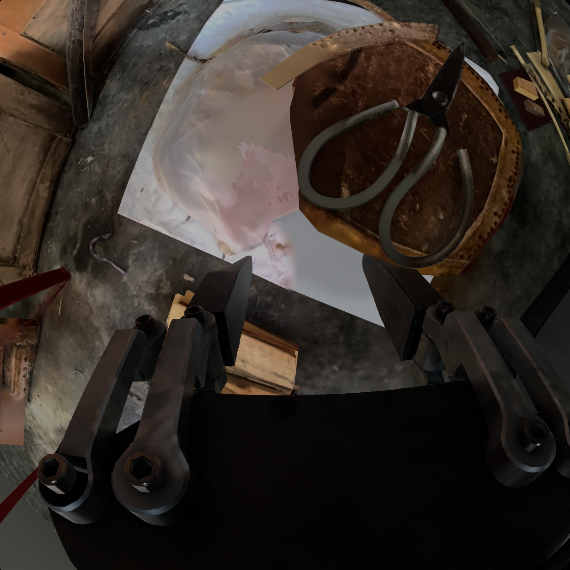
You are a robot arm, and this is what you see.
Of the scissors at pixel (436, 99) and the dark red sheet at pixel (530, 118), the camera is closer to the scissors.
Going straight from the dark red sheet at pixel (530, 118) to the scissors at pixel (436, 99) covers 0.410 m.
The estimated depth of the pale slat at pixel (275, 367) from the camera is 0.349 m.
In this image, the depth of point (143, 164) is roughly 0.376 m.
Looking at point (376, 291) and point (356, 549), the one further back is point (376, 291).
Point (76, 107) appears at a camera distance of 0.324 m.
